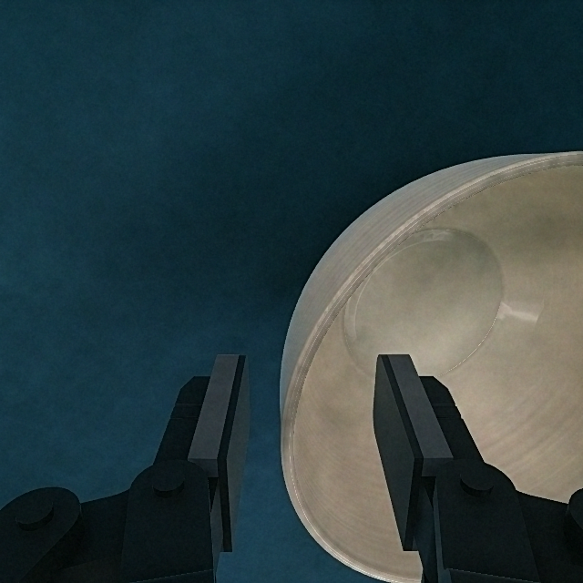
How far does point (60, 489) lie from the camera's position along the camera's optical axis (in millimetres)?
82

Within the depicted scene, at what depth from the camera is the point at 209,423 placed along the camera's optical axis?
0.099m

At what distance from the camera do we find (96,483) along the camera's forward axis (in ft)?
0.575

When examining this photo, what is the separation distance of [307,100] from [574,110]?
0.084m

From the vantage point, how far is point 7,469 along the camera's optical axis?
165 millimetres

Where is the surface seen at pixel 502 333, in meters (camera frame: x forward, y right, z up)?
(0.180, 0.071, -0.014)

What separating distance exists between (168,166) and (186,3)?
0.039 metres

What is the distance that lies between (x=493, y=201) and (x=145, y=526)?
12.2 cm

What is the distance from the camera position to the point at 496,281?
17.4 centimetres

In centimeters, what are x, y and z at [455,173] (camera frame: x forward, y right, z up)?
(11.0, 3.4, 2.4)

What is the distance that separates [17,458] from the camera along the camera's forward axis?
6.48 inches

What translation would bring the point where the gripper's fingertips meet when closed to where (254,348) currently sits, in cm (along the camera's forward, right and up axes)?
(4.6, -1.7, 0.8)

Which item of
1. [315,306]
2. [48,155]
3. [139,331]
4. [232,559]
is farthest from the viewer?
[232,559]

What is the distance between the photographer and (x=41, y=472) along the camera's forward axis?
0.553ft

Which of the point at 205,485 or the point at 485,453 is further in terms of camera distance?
the point at 485,453

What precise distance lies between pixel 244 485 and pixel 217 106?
12.8cm

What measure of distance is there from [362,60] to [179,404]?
0.099m

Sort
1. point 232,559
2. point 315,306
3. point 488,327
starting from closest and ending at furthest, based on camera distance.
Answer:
point 315,306, point 488,327, point 232,559

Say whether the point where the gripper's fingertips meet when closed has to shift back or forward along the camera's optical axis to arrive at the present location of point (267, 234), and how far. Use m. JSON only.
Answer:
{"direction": "forward", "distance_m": 0.032}

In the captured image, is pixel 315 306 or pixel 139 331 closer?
pixel 315 306

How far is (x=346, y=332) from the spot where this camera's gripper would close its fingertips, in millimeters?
48

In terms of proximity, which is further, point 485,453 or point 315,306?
point 485,453

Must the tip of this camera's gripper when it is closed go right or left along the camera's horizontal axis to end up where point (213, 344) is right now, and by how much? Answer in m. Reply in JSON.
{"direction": "left", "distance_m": 0.029}

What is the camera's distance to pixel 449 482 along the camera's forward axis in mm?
84

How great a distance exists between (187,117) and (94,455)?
0.356 feet

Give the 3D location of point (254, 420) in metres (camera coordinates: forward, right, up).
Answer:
(0.180, -0.012, -0.043)

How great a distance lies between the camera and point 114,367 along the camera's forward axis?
0.525ft
